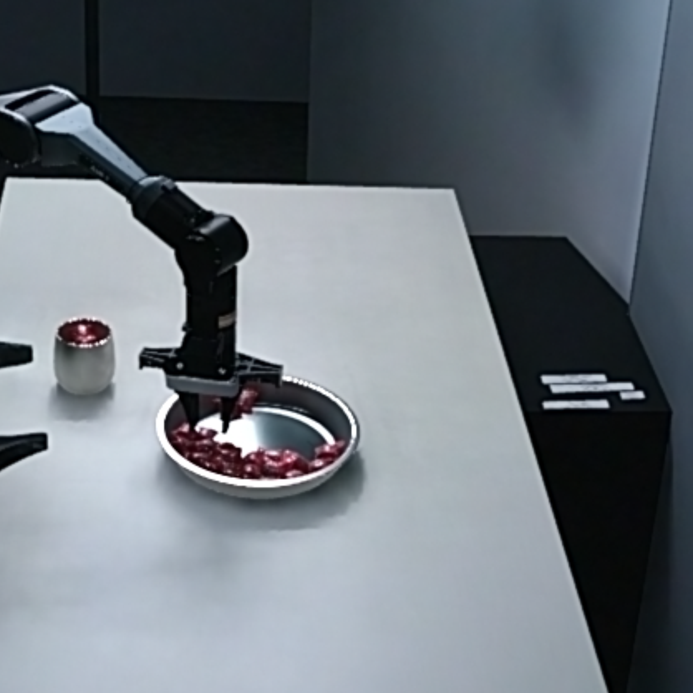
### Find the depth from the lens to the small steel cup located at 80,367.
1.97 metres

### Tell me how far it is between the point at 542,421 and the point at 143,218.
0.80 metres

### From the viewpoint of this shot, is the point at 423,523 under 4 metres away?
Yes

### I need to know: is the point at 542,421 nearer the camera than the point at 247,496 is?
No

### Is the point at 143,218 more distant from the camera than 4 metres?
No

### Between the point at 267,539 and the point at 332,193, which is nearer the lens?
The point at 267,539

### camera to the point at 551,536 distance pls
1.82 metres

